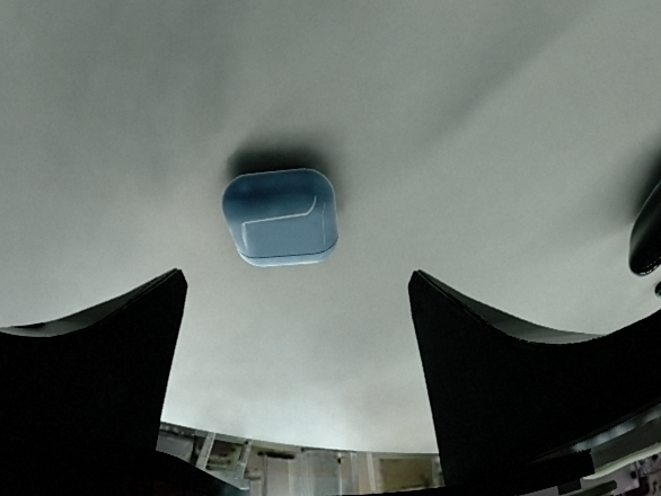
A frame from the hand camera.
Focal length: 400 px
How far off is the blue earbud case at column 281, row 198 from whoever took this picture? I'd estimate 5.8 inches.
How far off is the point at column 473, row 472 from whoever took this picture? I'd estimate 3.6 inches.
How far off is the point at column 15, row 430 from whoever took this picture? I'd estimate 1.0 inches.
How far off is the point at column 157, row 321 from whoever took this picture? I'd estimate 4.7 inches.
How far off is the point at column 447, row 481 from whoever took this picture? I'd estimate 4.3 inches.
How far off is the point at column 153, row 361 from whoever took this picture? I'd estimate 4.6 inches.
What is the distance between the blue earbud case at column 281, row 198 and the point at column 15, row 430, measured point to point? Somewhere around 4.9 inches.
